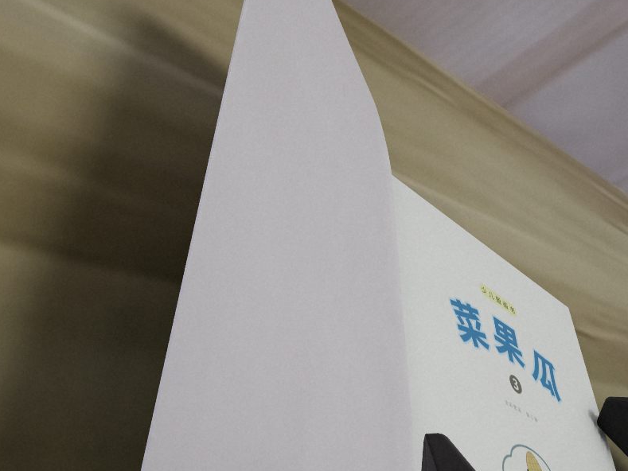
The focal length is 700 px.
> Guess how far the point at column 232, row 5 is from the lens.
29.6 cm
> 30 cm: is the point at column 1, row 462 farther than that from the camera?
No
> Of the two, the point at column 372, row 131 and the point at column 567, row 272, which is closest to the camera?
The point at column 372, row 131
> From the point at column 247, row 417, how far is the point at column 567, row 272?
35.4 cm
